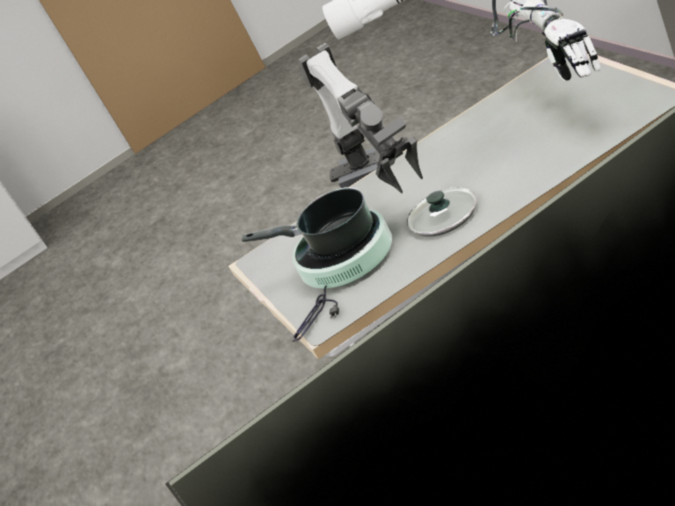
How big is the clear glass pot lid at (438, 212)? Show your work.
Actual span ≈ 19.7 cm
Opposite edges: (408, 228), (475, 195)
Span in pixels = √((475 - 408)² + (228 - 195)²) = 75 px
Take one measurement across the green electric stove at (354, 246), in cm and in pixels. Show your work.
Actual span ≈ 26.8 cm
Opposite edges: (298, 271), (391, 231)
Span in pixels = √((391 - 298)² + (271 - 231)²) = 101 px
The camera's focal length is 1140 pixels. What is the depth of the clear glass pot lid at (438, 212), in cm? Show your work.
Distance = focal length × actual span / span in pixels = 1140 × 19.7 / 75 = 299.4 cm
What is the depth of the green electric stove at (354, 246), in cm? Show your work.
Distance = focal length × actual span / span in pixels = 1140 × 26.8 / 101 = 302.5 cm
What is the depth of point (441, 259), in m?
2.910
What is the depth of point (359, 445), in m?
1.959
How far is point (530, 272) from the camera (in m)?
2.006
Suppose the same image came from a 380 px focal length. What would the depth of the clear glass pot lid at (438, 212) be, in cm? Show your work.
Distance = focal length × actual span / span in pixels = 380 × 19.7 / 75 = 99.8 cm
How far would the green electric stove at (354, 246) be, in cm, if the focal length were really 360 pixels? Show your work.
Distance = focal length × actual span / span in pixels = 360 × 26.8 / 101 = 95.5 cm
